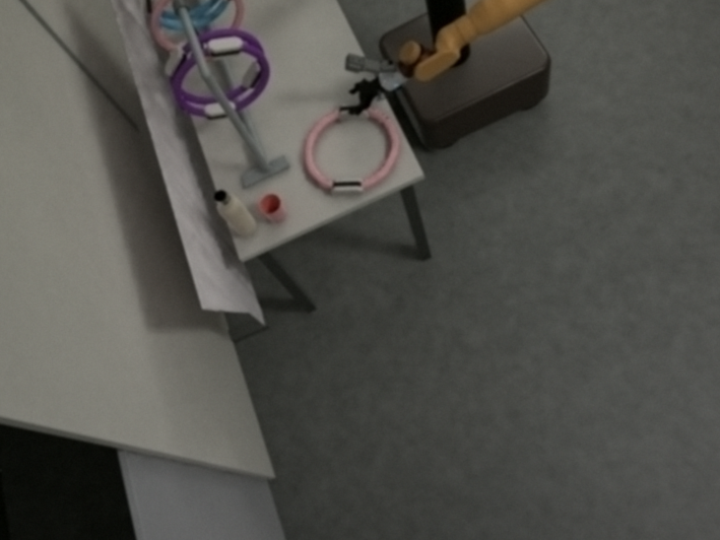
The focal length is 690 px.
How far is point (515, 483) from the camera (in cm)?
228.3
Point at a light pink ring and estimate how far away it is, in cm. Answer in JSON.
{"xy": [358, 185], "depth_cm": 196.9}
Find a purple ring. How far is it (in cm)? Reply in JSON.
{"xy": [235, 45], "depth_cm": 182.1}
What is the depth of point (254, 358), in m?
2.697
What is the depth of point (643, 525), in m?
2.140
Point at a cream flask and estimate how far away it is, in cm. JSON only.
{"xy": [224, 201], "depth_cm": 186.7}
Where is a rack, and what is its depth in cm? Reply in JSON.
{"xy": [248, 129], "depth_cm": 213.3}
